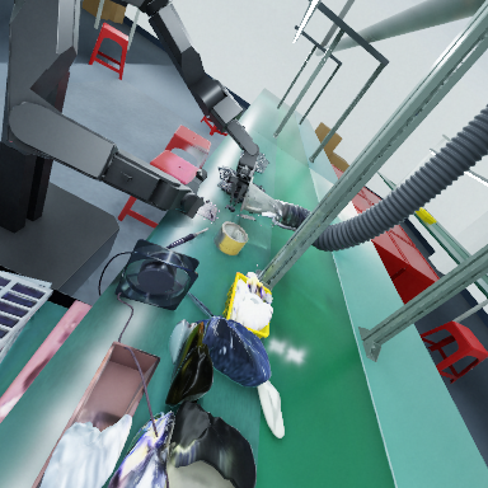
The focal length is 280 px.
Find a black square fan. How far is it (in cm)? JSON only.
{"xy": [162, 281], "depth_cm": 53.8}
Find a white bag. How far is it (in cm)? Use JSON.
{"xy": [97, 456], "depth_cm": 32.0}
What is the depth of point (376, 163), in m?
0.573
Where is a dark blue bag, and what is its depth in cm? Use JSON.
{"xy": [252, 361], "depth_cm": 51.5}
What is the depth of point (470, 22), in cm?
46.5
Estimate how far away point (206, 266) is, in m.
0.755
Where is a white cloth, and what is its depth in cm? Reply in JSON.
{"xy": [263, 314], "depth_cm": 64.4}
